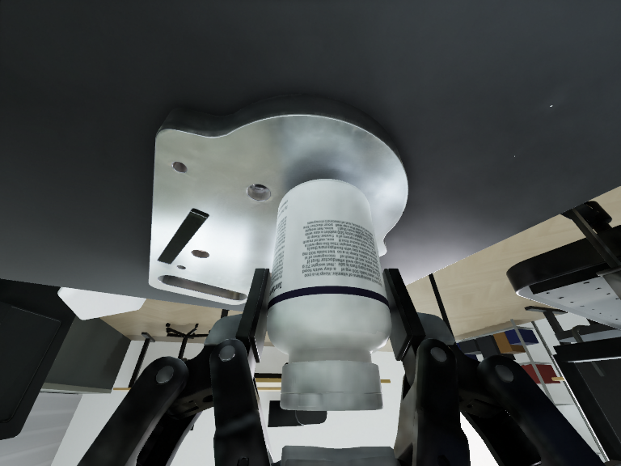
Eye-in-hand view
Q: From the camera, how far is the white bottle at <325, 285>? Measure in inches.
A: Roughly 3.5 inches.
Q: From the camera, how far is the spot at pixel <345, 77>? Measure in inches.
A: Roughly 4.5 inches.
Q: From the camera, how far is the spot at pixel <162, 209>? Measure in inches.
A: Roughly 6.4 inches.
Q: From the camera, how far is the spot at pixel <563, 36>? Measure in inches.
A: Roughly 4.1 inches.
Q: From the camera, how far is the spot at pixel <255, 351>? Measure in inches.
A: Roughly 3.7 inches.
